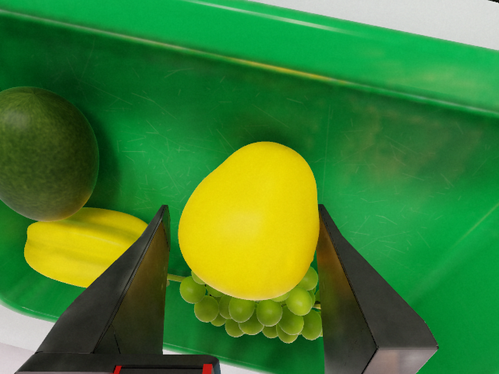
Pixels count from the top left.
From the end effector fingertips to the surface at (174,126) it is 2.9 inches.
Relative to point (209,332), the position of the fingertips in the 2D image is higher.
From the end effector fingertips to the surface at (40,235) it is 6.0 inches.
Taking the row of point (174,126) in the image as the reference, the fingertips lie below it.
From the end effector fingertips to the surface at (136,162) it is 3.5 inches.
